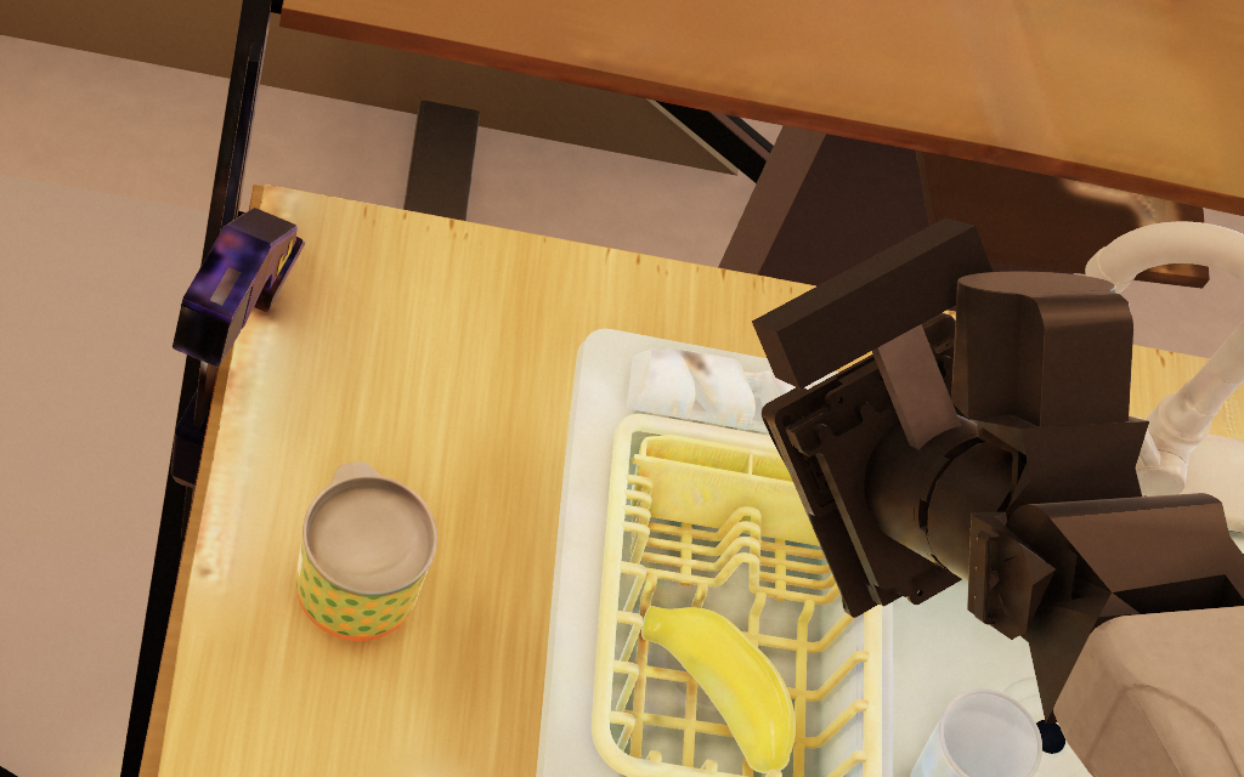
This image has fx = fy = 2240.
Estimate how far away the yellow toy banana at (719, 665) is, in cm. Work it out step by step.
Actual size ≈ 8.7 cm
Edge pixels: (673, 609), (791, 751)
Size in the image = √((791 - 673)² + (751 - 609)²) = 185 px
Depth = focal length × actual size / size in the image = 2240 × 8.7 / 185 = 105.3 cm
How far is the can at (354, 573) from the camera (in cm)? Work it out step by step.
Actual size ≈ 8.1 cm
Edge pixels: (330, 633), (392, 479)
Size in the image = √((392 - 330)² + (633 - 479)²) = 166 px
Depth = focal length × actual size / size in the image = 2240 × 8.1 / 166 = 109.3 cm
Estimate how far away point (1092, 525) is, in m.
0.746
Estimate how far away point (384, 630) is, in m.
1.087
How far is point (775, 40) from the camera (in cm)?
124.2
